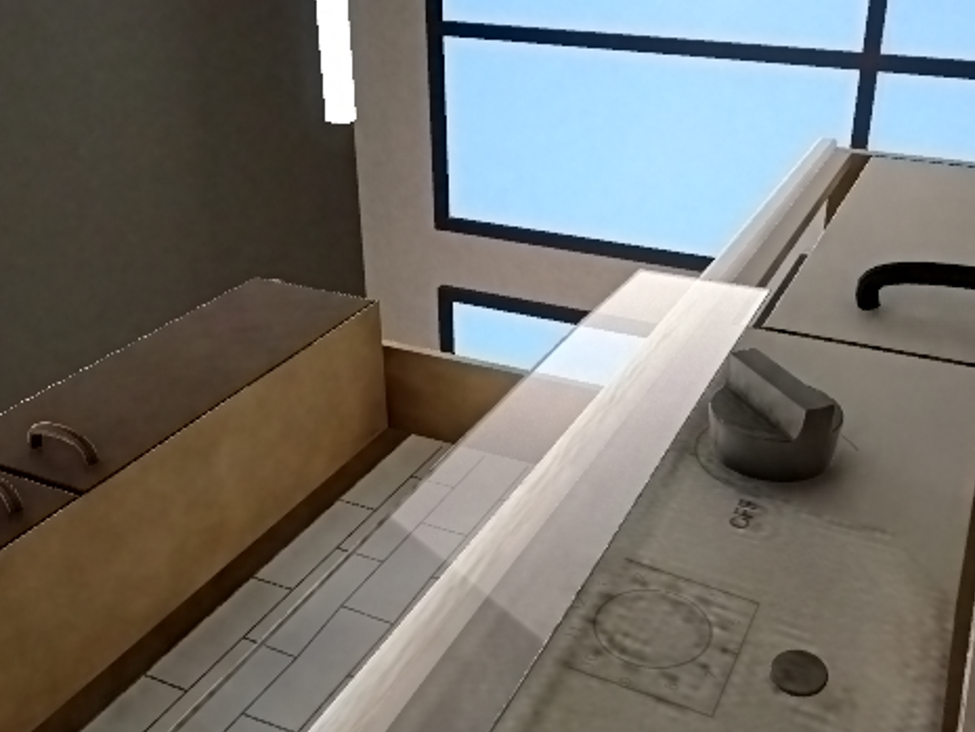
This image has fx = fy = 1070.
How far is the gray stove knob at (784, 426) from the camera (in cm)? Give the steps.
Actual span ≈ 3.9 cm
Endpoints: (712, 396), (836, 448)
Apparent span = √((836 - 712)² + (448 - 396)²) = 134 px
Depth = focal length × actual span / apparent span = 1070 × 3.9 / 134 = 31.1 cm
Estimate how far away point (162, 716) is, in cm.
58.8
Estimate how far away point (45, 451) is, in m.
0.62
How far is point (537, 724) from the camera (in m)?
0.23
